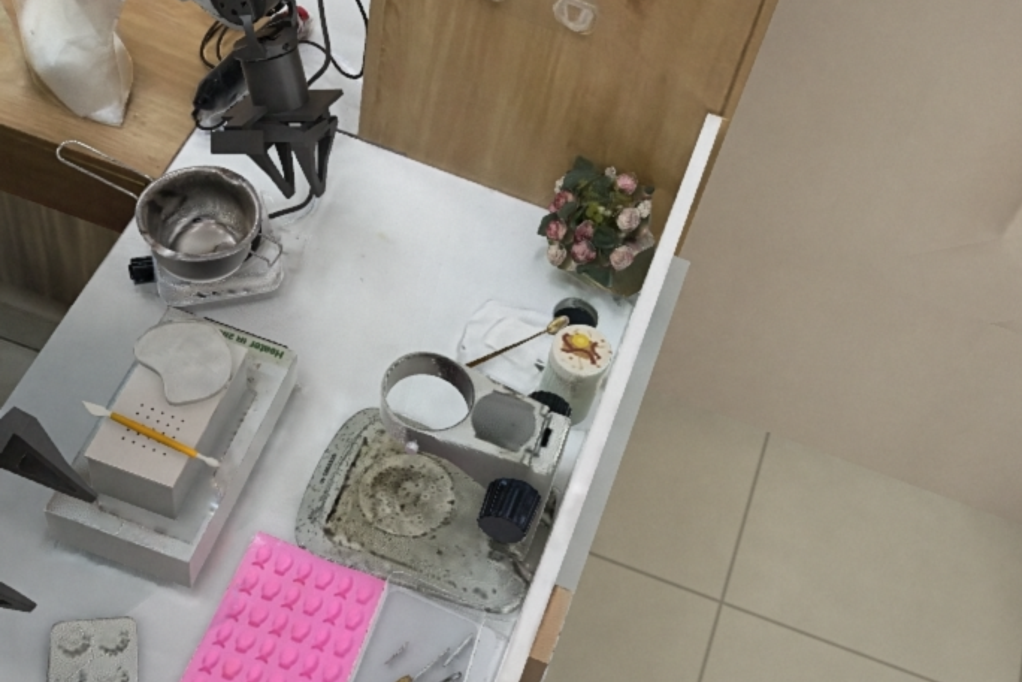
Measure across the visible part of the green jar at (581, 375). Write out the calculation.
True size ≈ 6.2 cm
Edges: (547, 361), (600, 384)
Size in the image = √((600 - 547)² + (384 - 361)²) = 58 px
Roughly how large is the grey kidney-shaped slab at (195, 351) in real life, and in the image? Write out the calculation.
True size ≈ 7.3 cm
Edges: (160, 378), (221, 333)
Size in the image = √((221 - 160)² + (378 - 333)²) = 76 px
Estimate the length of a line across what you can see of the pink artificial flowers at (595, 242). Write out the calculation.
True size ≈ 13.6 cm
Edges: (581, 281), (621, 175)
Size in the image = √((621 - 581)² + (281 - 175)²) = 113 px
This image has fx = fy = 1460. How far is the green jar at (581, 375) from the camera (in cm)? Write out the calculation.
Distance from the camera = focal length · true size / size in the image = 1460 · 6.2 / 58 = 156.1 cm
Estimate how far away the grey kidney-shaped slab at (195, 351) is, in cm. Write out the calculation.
Distance from the camera = focal length · true size / size in the image = 1460 · 7.3 / 76 = 140.2 cm
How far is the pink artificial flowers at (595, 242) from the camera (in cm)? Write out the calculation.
Distance from the camera = focal length · true size / size in the image = 1460 · 13.6 / 113 = 175.7 cm
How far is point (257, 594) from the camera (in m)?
1.415
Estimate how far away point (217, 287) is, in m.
1.581
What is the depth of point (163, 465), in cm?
132.5
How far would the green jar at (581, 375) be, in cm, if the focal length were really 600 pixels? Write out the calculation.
Distance from the camera = focal length · true size / size in the image = 600 · 6.2 / 58 = 64.1 cm
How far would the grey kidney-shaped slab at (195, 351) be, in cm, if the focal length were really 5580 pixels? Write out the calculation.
Distance from the camera = focal length · true size / size in the image = 5580 · 7.3 / 76 = 536.0 cm
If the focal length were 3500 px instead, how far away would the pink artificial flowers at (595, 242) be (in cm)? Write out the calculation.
Distance from the camera = focal length · true size / size in the image = 3500 · 13.6 / 113 = 421.2 cm
